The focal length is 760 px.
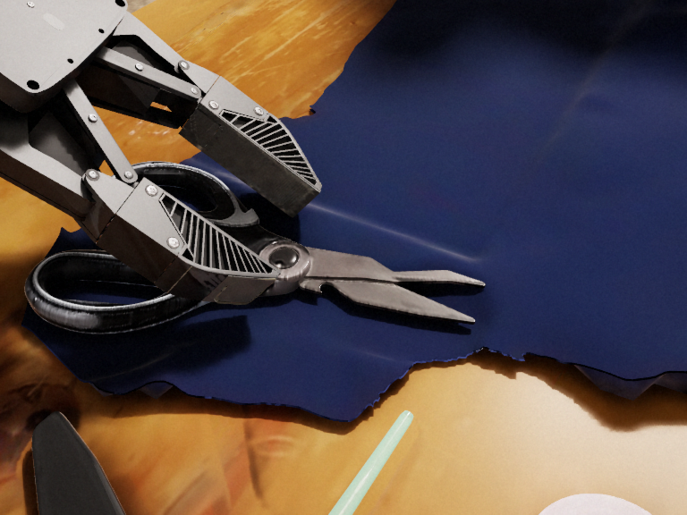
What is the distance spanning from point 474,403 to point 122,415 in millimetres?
146

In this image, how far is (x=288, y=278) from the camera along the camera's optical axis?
0.35 m

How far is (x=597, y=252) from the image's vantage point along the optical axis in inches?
13.98

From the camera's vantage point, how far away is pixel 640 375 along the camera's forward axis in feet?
0.97

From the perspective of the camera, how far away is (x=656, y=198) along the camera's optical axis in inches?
14.99

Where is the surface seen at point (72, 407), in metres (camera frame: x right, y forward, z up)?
(-0.114, 0.318, -0.063)

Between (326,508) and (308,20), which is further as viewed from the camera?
(308,20)

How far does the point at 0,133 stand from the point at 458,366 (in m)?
0.21

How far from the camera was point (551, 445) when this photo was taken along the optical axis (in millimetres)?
296

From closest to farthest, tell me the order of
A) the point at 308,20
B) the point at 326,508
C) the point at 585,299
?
the point at 326,508
the point at 585,299
the point at 308,20

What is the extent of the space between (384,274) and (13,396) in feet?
0.56

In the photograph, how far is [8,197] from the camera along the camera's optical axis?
418mm

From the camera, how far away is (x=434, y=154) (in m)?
0.42

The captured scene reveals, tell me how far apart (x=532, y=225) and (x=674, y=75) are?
0.17m

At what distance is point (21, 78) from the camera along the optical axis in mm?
282

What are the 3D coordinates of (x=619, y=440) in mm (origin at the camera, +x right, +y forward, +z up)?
(108, 296, -72)

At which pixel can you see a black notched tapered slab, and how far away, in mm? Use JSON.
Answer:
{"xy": [59, 493], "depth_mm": 280}

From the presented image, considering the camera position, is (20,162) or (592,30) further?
(592,30)
